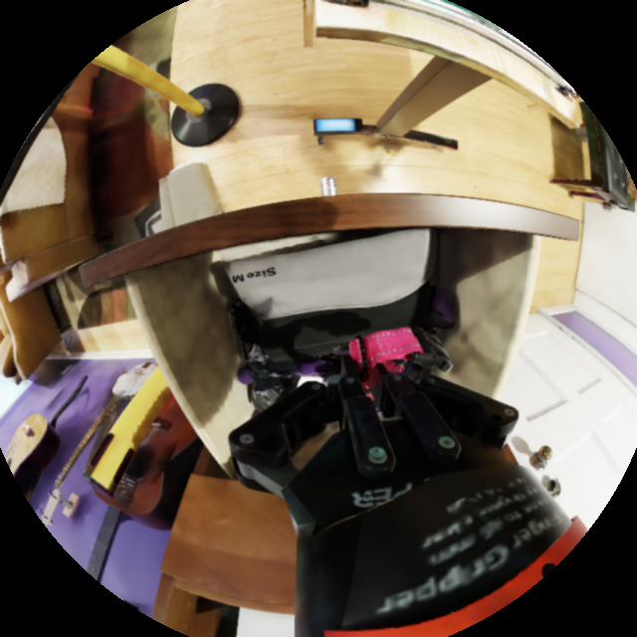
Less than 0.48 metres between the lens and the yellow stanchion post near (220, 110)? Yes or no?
No
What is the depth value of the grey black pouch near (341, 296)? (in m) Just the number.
0.198
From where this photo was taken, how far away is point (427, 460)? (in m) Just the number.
0.065
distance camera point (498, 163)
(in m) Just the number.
0.795
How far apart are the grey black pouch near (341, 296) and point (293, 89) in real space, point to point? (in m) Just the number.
1.125
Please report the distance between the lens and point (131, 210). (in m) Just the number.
0.902
